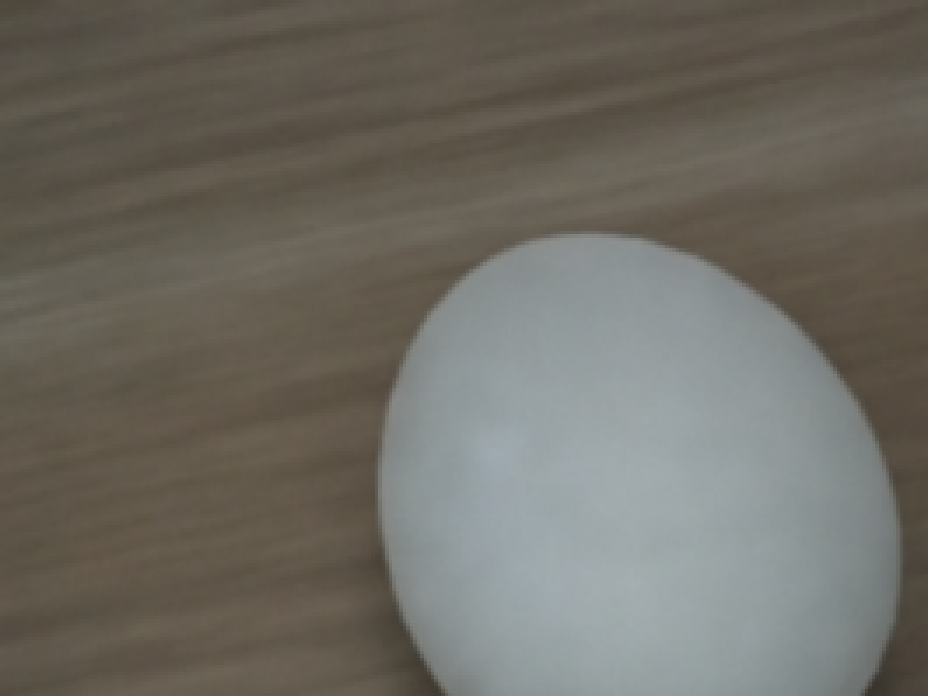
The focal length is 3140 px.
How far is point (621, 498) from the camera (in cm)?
25.6
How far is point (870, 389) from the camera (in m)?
0.310
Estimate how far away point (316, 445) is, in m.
0.309
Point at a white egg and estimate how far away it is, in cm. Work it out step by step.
Position in the image: (712, 466)
Edge pixels: (381, 521), (899, 521)
Apparent size = 899 − 381 = 518 px
True size ≈ 4.4 cm
Depth = focal length × true size ÷ apparent size = 3140 × 4.4 ÷ 518 = 26.7 cm
